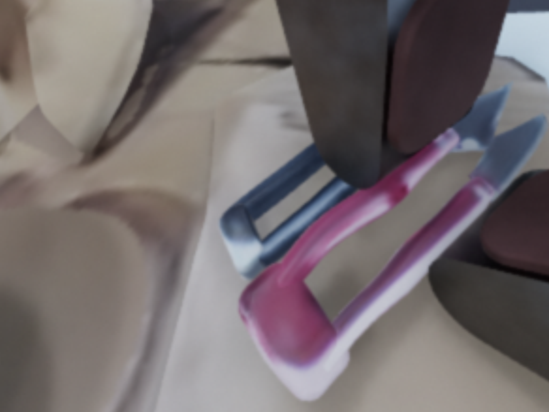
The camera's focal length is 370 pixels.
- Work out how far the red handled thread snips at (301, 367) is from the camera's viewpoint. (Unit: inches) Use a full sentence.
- The distance from the camera to the red handled thread snips at (301, 367) is 2.6 inches.
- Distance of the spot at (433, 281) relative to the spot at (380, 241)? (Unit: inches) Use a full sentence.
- The straight-line distance between the spot at (380, 241) and the spot at (433, 281) is 0.9 inches.
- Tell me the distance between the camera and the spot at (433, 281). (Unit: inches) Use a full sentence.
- Looking through the camera, the spot at (433, 281) is about 2.9 inches away.
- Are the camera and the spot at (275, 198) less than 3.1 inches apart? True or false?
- false
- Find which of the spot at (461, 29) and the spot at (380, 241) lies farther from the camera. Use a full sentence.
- When the spot at (461, 29) and the spot at (380, 241) are compared by camera distance, the farther is the spot at (380, 241).
